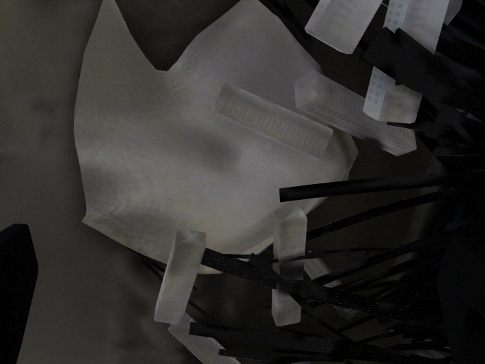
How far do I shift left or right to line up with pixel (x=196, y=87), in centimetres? Close to 1.2 cm left.
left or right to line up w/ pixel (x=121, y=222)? Left, judging by the image.
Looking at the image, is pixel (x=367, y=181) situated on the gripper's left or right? Going by the photo, right.
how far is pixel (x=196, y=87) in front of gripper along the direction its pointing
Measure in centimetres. It's 5.8 cm.
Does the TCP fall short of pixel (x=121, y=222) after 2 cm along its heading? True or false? True
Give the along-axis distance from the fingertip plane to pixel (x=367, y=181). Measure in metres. 0.015 m.
